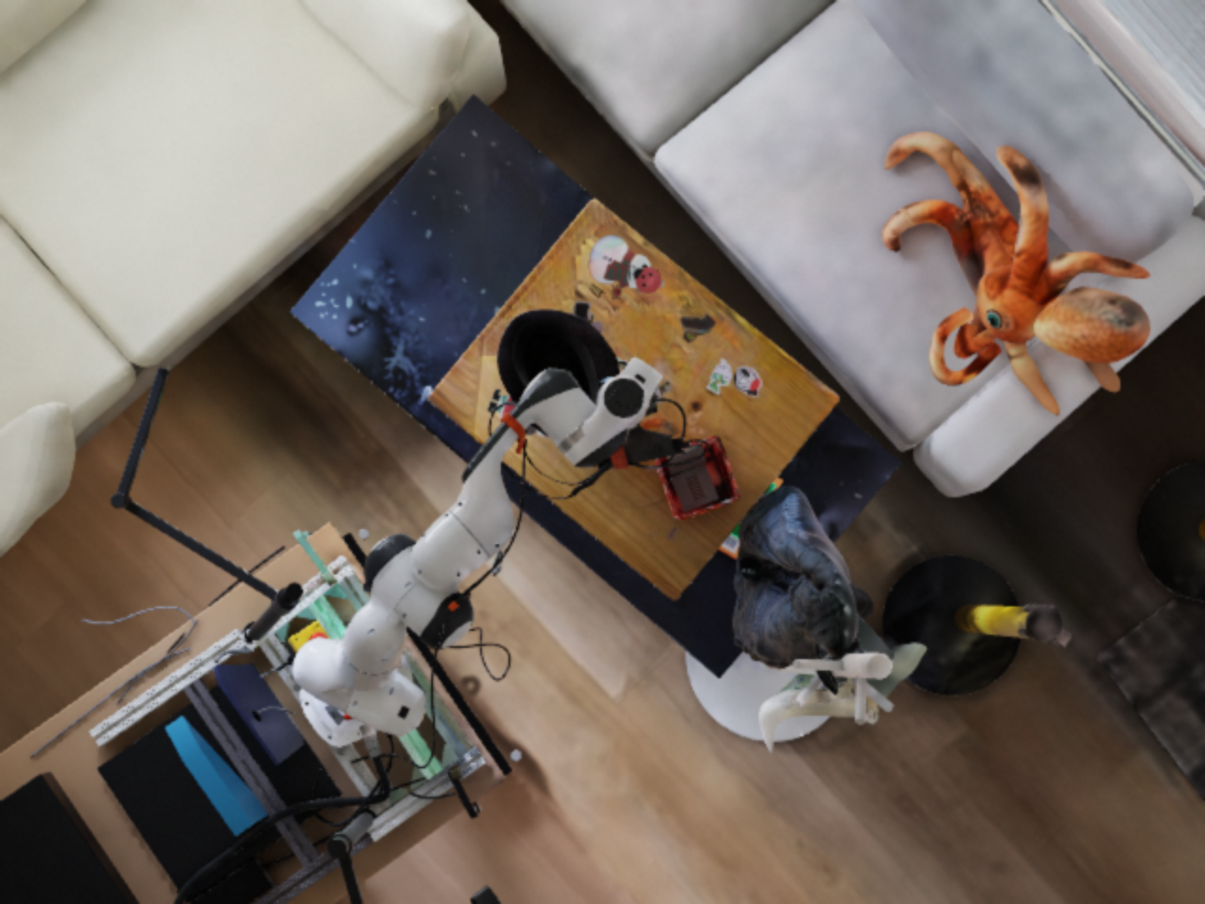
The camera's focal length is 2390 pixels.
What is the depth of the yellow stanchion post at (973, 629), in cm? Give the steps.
Real size ≈ 30.9 cm
Endpoints: (934, 557), (999, 677)
Apparent size = √((999 - 934)² + (677 - 557)²) = 136 px
Distance from the camera = focal length · real size / apparent size = 2390 · 30.9 / 136 = 543.0 cm
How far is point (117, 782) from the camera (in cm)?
471.1
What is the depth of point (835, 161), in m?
5.12
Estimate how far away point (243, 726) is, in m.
4.72
